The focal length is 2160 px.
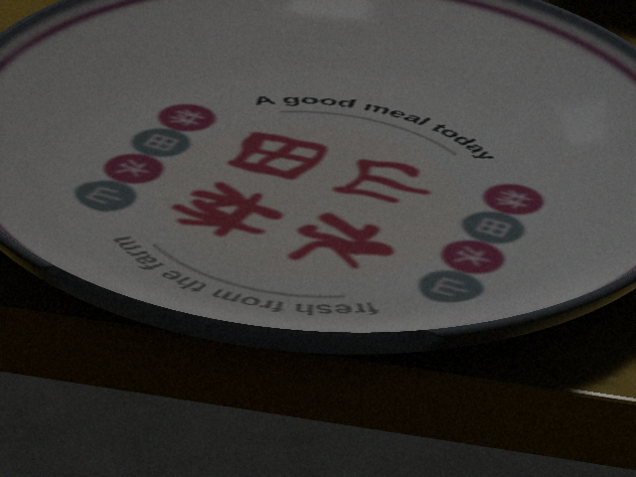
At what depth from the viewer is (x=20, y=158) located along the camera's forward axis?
0.499 metres

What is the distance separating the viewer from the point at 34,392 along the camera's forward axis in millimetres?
1693

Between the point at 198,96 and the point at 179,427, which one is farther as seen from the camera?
the point at 179,427

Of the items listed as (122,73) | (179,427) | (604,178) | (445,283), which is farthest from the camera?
(179,427)

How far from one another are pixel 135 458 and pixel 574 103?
1128mm

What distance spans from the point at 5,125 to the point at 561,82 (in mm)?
140

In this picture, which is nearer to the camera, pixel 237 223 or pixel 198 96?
pixel 237 223

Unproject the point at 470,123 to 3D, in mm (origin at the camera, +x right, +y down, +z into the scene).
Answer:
(38, -28, 534)

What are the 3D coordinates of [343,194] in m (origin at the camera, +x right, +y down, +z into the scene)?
(0.006, -0.010, 0.502)

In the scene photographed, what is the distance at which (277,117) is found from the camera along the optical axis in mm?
532

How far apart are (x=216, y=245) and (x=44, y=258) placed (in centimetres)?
4.5

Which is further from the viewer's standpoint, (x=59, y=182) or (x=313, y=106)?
(x=313, y=106)

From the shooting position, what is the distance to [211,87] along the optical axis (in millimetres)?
544

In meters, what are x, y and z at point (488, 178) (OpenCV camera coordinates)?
(0.040, -0.014, 0.511)

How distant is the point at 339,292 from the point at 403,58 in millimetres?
111

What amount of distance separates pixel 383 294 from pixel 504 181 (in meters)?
0.059

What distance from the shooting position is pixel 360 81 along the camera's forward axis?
0.551 metres

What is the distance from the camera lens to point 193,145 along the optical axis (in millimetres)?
518

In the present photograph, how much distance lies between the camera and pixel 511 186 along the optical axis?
50.9 centimetres

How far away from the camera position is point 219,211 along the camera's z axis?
0.493m

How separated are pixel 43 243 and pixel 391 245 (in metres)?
0.078

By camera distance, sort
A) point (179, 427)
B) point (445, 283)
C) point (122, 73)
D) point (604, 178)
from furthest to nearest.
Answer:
point (179, 427) > point (122, 73) > point (604, 178) > point (445, 283)

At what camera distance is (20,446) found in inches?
64.28
